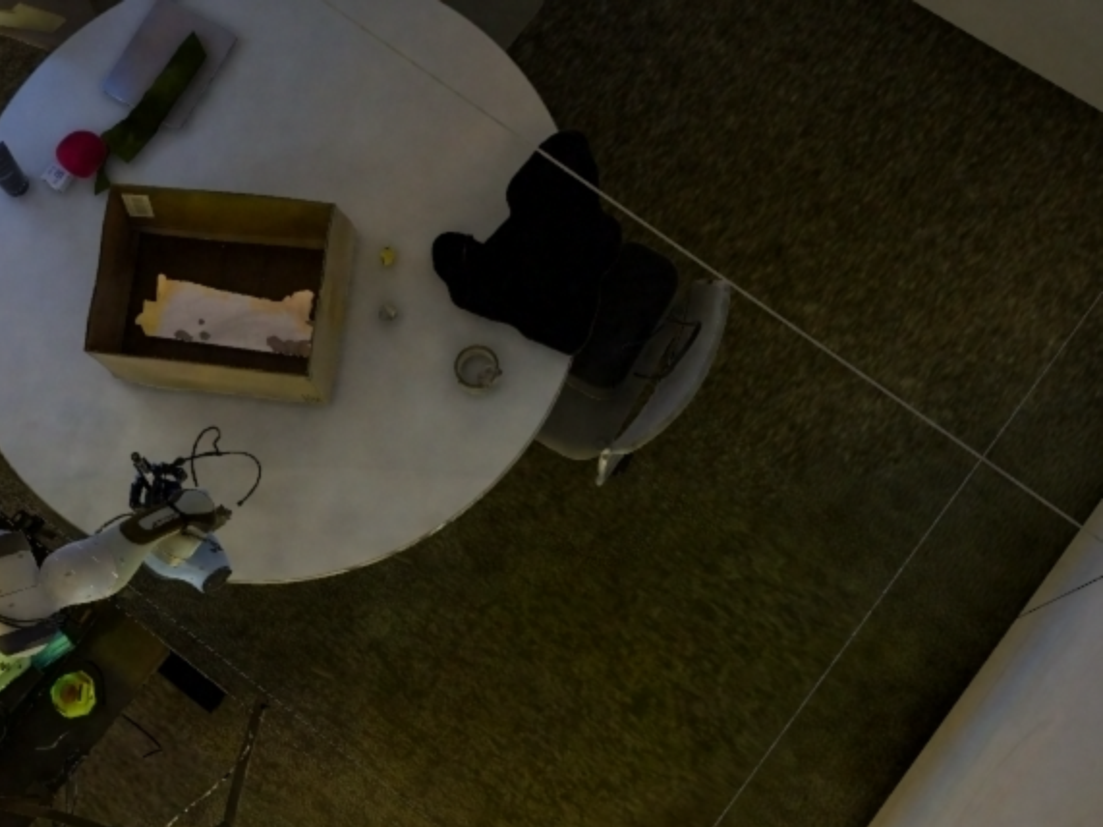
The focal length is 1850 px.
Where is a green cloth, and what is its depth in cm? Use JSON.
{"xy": [165, 87], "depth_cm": 402.1}
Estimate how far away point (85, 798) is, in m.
4.51
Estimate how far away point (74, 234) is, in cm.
401.1
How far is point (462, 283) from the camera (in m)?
3.86
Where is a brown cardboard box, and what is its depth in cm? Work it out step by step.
Pixel: (269, 256)
Edges: (96, 276), (343, 307)
Apparent size = √((343 - 96)² + (307 - 276)²) = 249 px
Real size ≈ 50.4 cm
Depth = focal length · real size / apparent size = 1850 · 50.4 / 249 = 374.5 cm
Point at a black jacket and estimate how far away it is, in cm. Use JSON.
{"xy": [553, 225], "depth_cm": 382.1}
